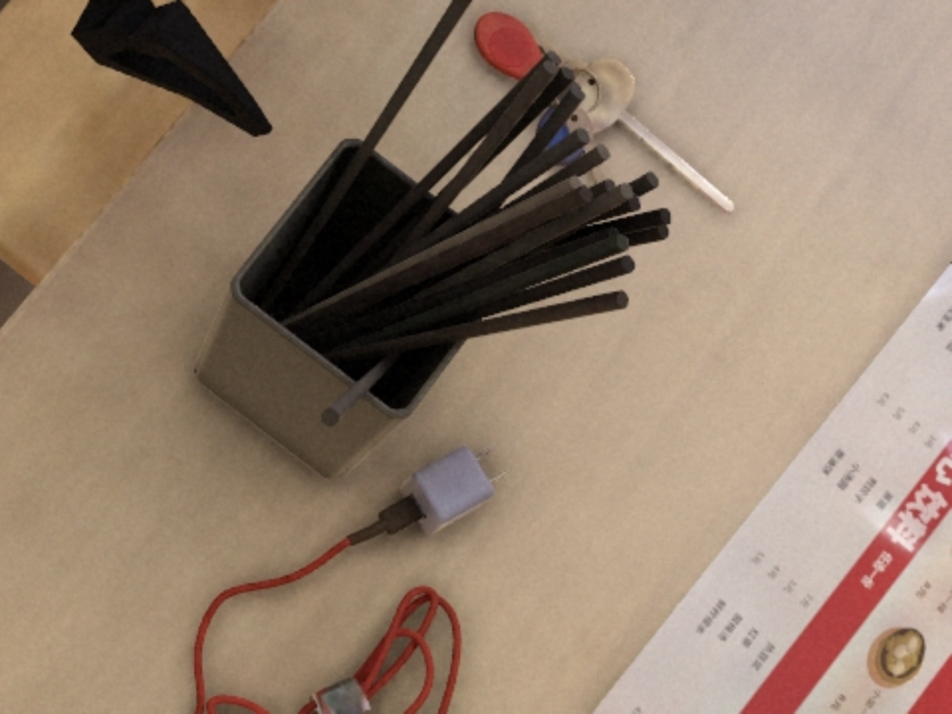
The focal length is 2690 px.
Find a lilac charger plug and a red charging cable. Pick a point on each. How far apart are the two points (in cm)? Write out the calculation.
Lilac charger plug: pixel (443, 490), depth ≈ 118.4 cm
Red charging cable: pixel (352, 701), depth ≈ 115.1 cm
Offset across the image ≈ 9.7 cm
Depth offset = 118.4 − 115.1 = 3.3 cm
Total distance = √(offset across the image² + depth offset²) = √(9.7² + 3.3²) = 10.2 cm
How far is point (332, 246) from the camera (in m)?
1.207
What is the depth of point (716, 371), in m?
1.257
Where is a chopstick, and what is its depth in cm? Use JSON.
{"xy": [500, 195], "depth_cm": 107.4}
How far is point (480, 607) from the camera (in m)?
1.202
